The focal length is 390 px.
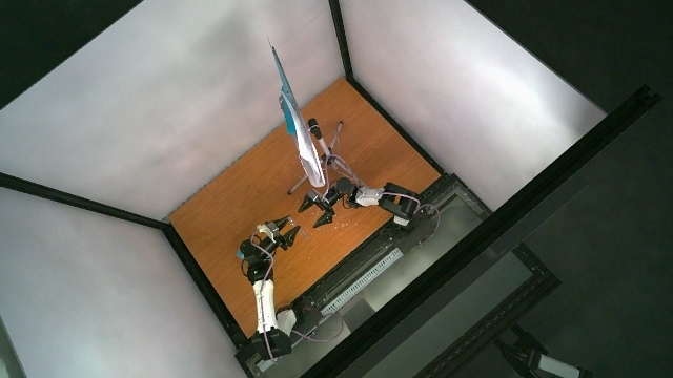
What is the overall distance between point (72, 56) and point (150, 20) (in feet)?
0.738

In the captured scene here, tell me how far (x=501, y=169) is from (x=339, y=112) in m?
0.852

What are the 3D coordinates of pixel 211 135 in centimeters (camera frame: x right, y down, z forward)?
(-53.4, -22.7, 166.9)

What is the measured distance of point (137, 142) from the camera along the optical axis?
141.6 cm

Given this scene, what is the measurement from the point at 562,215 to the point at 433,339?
130.3 centimetres

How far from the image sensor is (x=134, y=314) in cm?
127.8

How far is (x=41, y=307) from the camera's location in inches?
38.48

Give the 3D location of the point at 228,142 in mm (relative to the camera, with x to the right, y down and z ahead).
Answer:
(-494, -214, 1785)

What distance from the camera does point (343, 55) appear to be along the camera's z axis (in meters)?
1.793

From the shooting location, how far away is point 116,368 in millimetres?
1047

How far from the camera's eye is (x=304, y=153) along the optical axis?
1.045 meters

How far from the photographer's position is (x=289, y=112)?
1348 millimetres

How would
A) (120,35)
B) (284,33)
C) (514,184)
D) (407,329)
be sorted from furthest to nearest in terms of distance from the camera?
(284,33)
(514,184)
(120,35)
(407,329)

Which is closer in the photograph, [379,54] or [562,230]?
[379,54]

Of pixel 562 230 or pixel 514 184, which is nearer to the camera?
pixel 514 184

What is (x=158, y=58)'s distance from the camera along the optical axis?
1203 mm

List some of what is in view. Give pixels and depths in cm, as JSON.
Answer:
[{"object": "white music stand", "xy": [313, 130], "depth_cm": 129.9}]

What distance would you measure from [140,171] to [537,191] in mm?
1426
